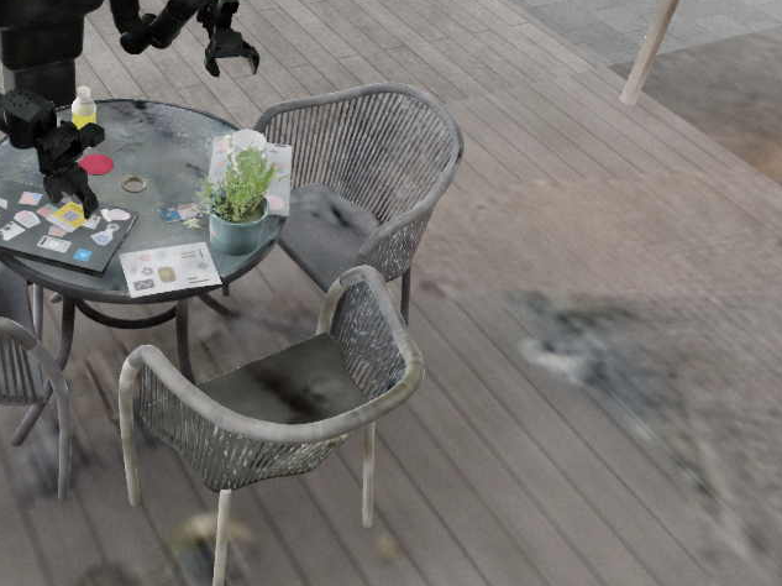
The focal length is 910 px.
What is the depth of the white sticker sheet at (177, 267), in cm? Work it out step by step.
Real span ~ 20.7 cm
Endpoints: (125, 276), (213, 262)
Apparent span = sqrt((213 - 125)**2 + (276 - 262)**2) = 89 px
Distance from the camera = focal length * real span / apparent span = 910 * 20.7 / 89 = 211.7 cm
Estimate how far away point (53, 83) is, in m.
2.578
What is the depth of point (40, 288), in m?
2.669
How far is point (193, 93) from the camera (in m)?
4.041
